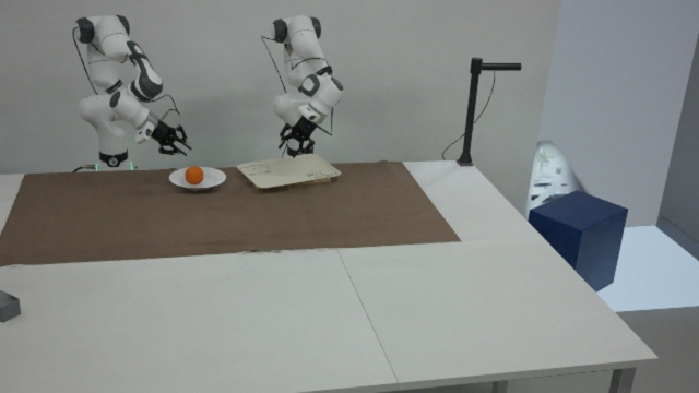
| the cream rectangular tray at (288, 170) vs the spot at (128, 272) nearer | spot at (128, 272) |
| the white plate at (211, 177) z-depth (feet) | 10.9 |
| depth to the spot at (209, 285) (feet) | 8.4 |
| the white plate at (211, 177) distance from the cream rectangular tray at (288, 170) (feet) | 1.1 |
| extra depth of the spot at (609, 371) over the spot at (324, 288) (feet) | 3.1 |
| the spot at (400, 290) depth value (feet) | 8.5 |
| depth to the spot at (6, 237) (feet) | 9.1 |
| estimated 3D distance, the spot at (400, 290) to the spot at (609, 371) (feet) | 4.7 |
